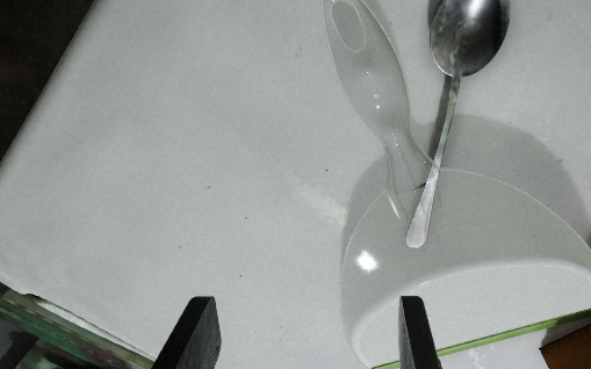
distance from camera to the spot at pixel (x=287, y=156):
24 cm.
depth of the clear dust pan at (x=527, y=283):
21 cm.
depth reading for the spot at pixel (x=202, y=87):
23 cm.
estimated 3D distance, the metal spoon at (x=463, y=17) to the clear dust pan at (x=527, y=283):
16 cm.
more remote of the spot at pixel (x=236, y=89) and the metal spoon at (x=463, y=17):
The spot at pixel (x=236, y=89).
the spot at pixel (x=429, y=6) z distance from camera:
18 cm.
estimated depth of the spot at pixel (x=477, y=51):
18 cm.
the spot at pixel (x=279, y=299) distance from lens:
31 cm.
